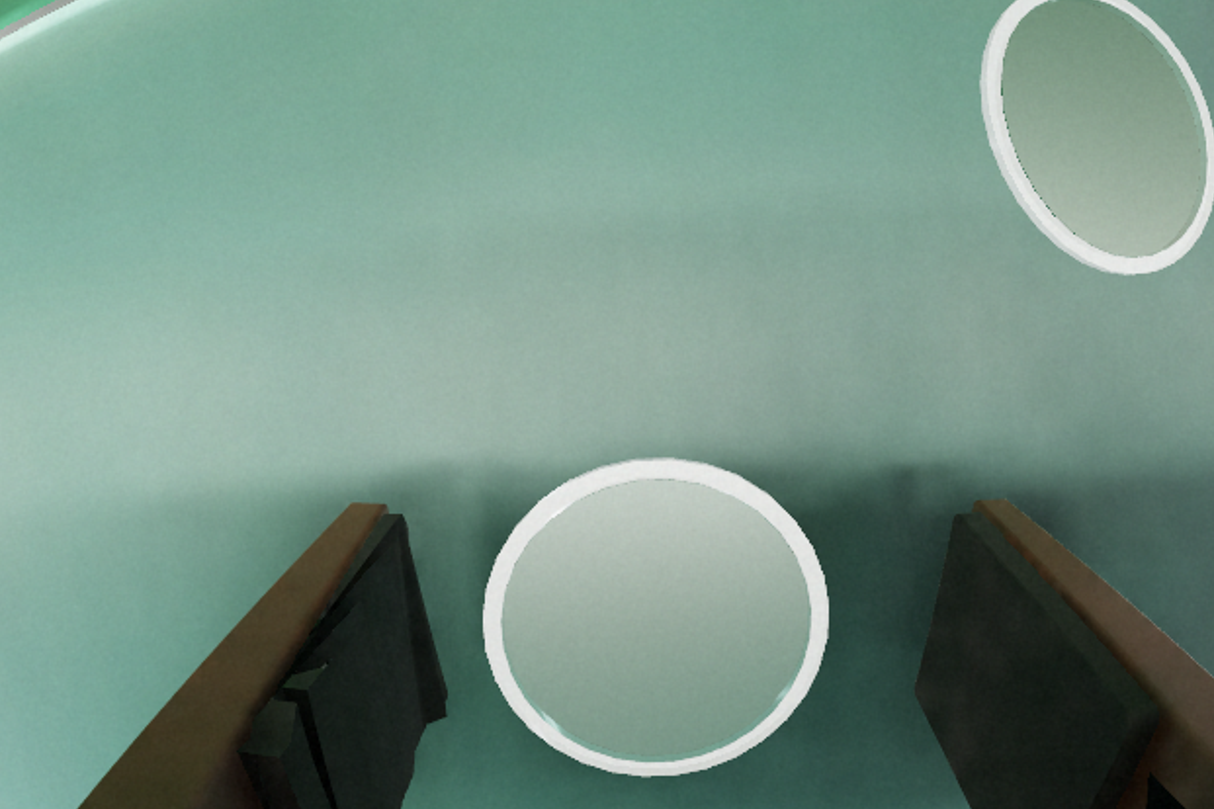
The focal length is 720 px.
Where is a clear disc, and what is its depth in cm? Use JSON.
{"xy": [706, 606], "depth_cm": 9.3}
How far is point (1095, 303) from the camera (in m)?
0.090
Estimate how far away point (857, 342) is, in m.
0.091
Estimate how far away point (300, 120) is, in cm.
8.7
